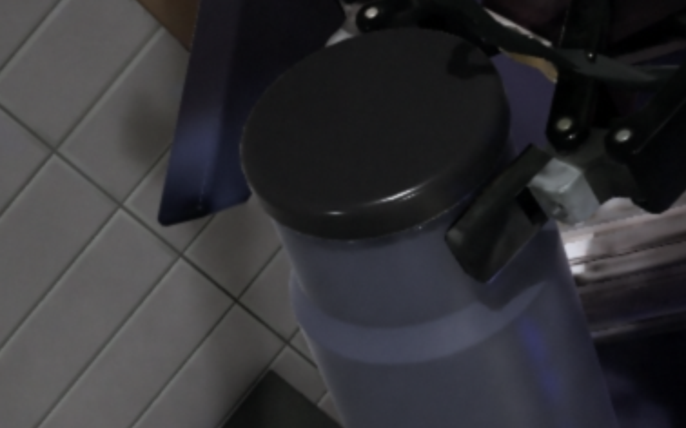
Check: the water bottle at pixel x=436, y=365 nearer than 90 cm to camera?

Yes

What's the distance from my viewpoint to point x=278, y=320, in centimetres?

Approx. 150.7 cm

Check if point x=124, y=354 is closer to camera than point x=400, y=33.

No

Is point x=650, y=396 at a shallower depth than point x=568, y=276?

No

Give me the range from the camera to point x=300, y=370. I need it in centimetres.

Approx. 155.1 cm

